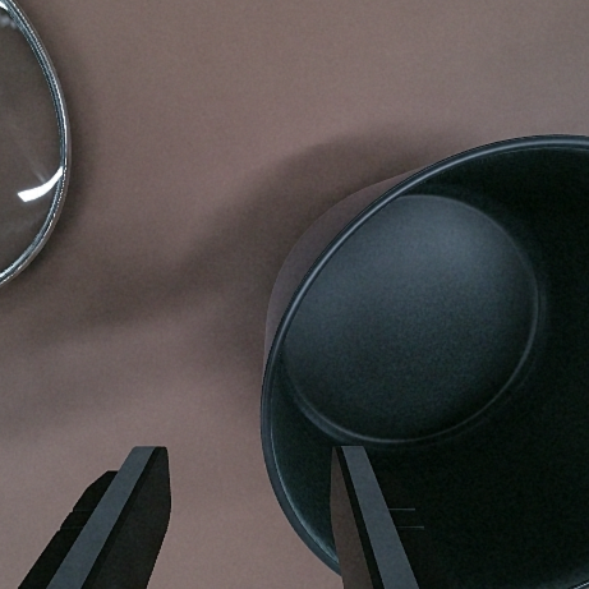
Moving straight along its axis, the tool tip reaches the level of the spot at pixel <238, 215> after 11.9 centimeters.
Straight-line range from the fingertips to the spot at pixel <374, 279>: 13.6 centimeters.
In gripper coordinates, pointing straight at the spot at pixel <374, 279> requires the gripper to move up.
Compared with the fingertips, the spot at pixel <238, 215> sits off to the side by 1.3 centimeters to the left.
